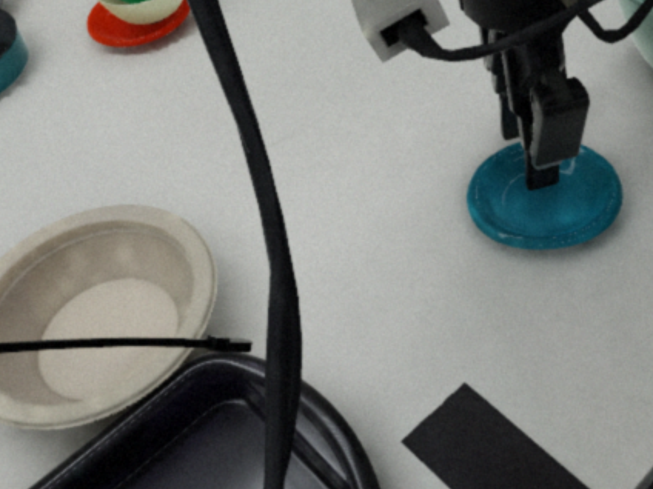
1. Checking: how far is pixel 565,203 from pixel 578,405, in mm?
about 145 mm
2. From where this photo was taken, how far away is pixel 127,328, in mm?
about 523 mm
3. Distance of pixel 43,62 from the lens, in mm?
about 728 mm
